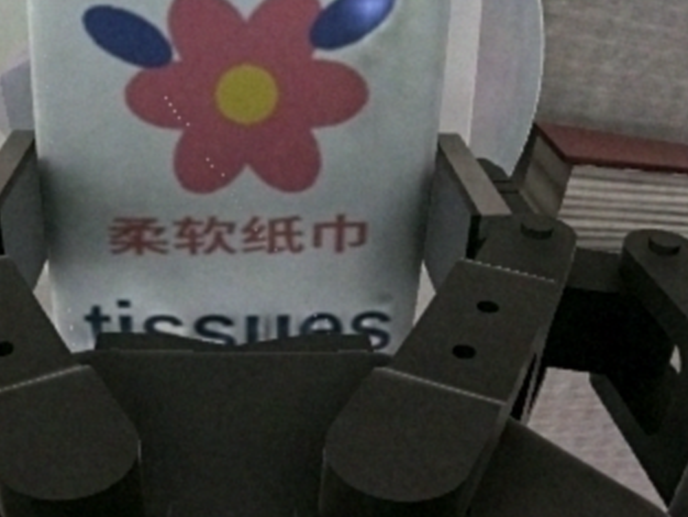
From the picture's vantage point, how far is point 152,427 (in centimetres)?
7.5

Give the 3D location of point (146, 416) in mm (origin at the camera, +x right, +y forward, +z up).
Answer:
(-19, 76, -16)

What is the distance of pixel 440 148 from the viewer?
14.1 cm

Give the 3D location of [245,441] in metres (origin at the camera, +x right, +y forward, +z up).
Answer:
(-0.009, 0.075, -0.017)

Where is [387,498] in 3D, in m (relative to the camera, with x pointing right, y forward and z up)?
(0.003, 0.058, -0.018)

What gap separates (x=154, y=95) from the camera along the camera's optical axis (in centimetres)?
12.6

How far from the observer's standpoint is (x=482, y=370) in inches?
3.02

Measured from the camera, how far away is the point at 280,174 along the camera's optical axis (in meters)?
0.136

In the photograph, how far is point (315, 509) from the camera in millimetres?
67

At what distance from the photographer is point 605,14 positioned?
233 mm

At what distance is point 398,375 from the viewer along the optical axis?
2.84 inches

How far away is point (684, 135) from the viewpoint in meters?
0.258
